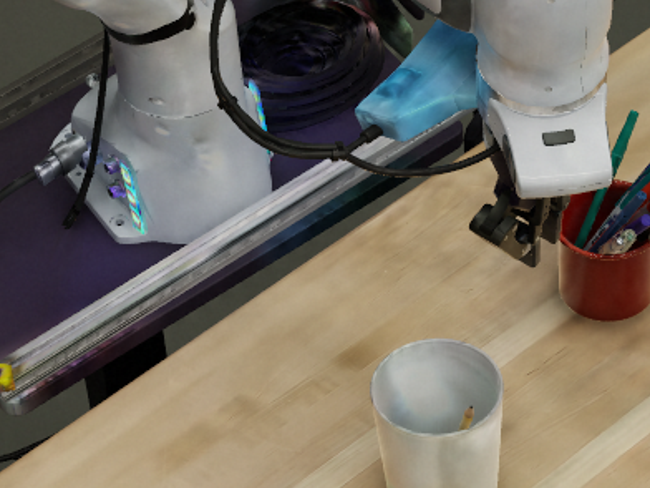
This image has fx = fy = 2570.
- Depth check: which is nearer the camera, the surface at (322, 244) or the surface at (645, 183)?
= surface at (645, 183)
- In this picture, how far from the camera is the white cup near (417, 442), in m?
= 1.87
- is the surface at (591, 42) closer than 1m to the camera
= No.
